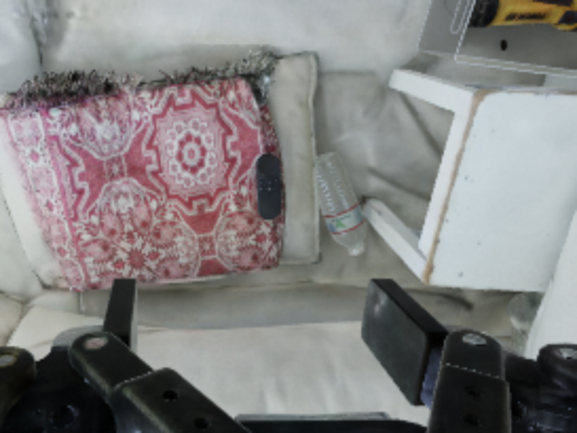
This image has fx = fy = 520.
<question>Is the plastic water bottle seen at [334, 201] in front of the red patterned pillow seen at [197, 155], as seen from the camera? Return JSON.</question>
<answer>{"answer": false}</answer>
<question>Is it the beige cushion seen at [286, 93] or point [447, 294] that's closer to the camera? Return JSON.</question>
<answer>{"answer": "beige cushion seen at [286, 93]"}</answer>
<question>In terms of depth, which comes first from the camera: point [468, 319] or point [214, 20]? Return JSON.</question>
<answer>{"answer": "point [214, 20]"}</answer>
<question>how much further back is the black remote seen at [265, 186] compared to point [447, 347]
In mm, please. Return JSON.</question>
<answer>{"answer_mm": 731}</answer>
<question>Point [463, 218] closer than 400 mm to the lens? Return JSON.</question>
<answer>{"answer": false}</answer>
